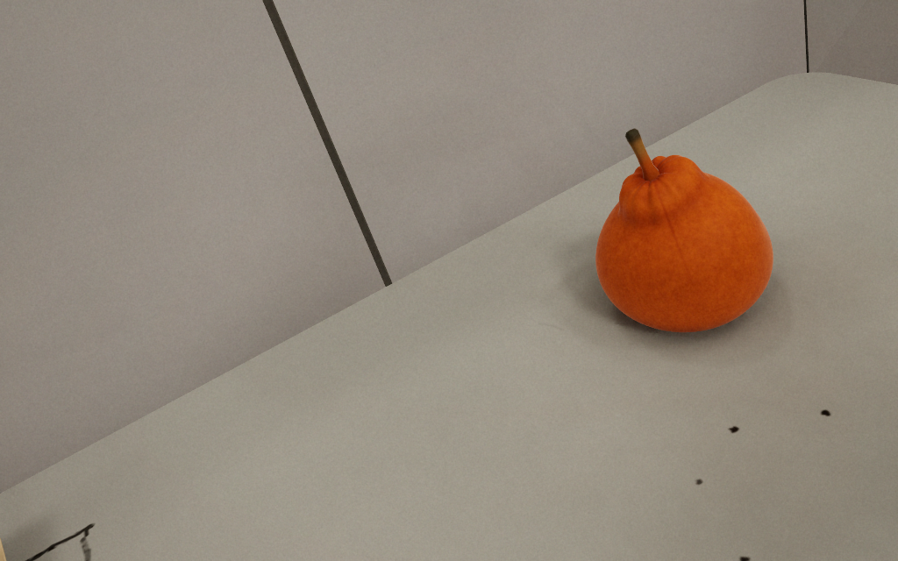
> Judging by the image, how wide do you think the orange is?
about 7.8cm
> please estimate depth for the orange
about 29.6cm
